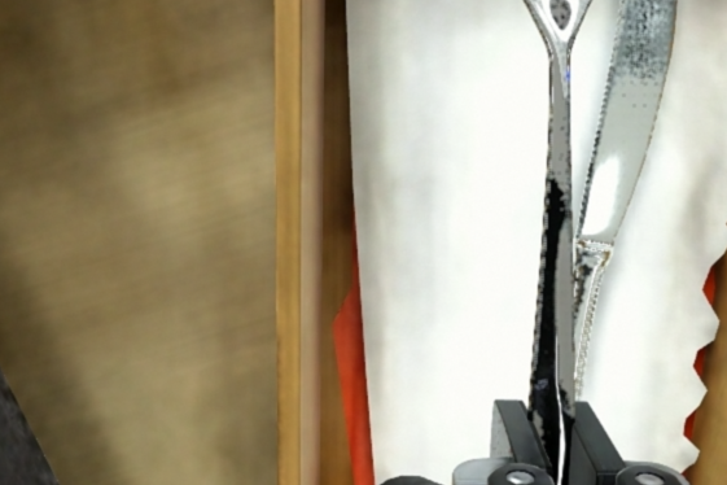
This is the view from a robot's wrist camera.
Would a move to the left bring the gripper in line with the table knife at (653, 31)?
nope

Find the distance between the table knife and the camera. (in cm) Digits only.
21.8

In the gripper's frame, where vertically is the table knife compared with the gripper's line of pointing? (in cm) Digits only. Count down as positive.
-10.4

